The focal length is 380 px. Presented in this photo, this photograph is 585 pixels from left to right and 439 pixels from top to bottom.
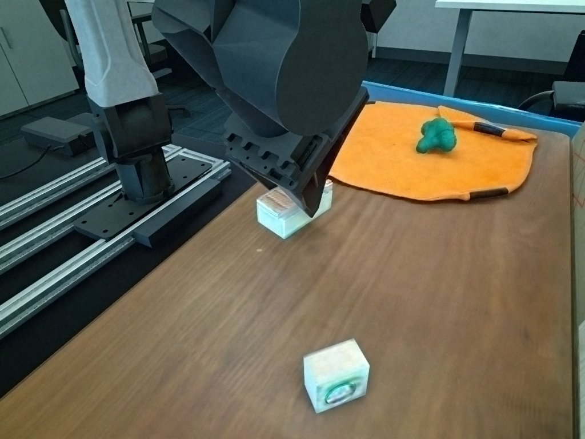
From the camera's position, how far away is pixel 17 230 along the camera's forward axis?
0.508 meters

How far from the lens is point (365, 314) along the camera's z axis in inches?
12.04

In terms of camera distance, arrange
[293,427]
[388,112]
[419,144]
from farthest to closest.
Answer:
[388,112] → [419,144] → [293,427]

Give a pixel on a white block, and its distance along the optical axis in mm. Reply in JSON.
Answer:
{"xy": [342, 382], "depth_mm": 232}

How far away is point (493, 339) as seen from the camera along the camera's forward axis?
0.283 meters

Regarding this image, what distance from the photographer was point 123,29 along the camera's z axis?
37.9 cm

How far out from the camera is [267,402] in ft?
0.826

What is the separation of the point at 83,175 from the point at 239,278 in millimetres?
373

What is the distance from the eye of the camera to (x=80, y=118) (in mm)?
822

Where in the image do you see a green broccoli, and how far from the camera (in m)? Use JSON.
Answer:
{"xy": [433, 135], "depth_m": 0.500}

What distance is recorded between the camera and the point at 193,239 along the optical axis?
0.391m

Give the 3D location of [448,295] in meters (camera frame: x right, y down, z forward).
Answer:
(0.130, 0.064, 0.318)

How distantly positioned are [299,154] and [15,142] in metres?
0.719

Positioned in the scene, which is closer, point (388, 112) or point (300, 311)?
point (300, 311)

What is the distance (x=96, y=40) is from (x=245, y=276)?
0.888ft

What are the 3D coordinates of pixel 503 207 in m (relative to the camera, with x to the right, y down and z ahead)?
(0.228, -0.013, 0.412)

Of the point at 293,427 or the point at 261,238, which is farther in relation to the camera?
the point at 261,238

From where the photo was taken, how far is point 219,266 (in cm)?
35.8

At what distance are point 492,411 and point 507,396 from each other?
0.64 inches
